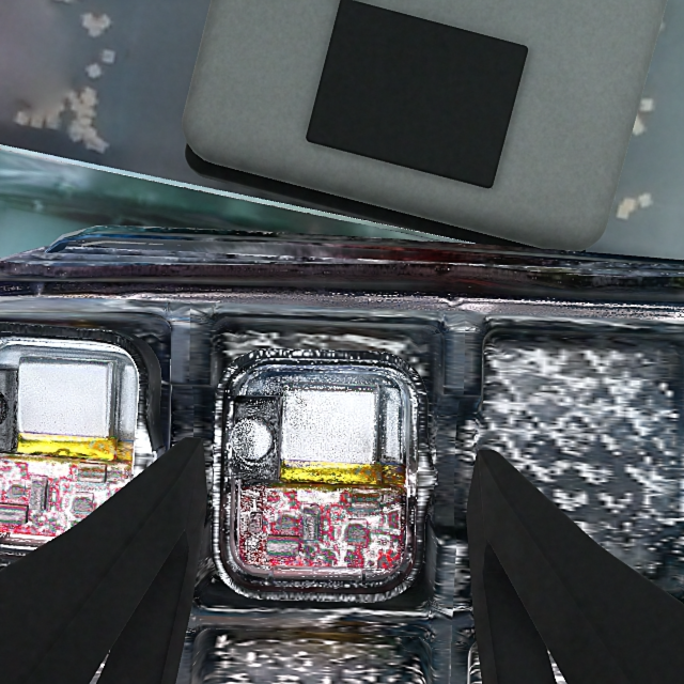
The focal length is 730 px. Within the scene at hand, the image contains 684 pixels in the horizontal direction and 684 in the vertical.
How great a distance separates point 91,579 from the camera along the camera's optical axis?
70mm

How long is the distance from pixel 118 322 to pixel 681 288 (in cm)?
10.9

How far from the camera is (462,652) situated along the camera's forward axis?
0.13 meters

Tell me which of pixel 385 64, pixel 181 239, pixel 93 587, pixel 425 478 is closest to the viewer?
pixel 93 587

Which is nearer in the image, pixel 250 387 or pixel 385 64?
pixel 250 387

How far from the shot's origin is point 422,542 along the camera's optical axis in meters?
0.13

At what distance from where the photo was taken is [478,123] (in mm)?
747

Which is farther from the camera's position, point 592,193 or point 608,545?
point 592,193

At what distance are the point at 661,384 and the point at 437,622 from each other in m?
0.06

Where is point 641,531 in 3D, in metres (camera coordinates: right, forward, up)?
(0.056, 0.137, -0.036)

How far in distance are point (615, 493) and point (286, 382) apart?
6.5cm

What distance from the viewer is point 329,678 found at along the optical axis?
0.14 m

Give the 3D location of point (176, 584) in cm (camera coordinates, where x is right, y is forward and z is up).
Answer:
(-2.3, 10.3, -3.4)

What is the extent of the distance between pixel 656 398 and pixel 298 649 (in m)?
0.08

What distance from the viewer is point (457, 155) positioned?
74.8 cm

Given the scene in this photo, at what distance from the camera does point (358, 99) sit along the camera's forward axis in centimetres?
74.5

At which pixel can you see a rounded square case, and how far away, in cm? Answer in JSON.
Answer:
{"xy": [314, 418], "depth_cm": 13.4}

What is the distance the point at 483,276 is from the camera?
5.58 inches
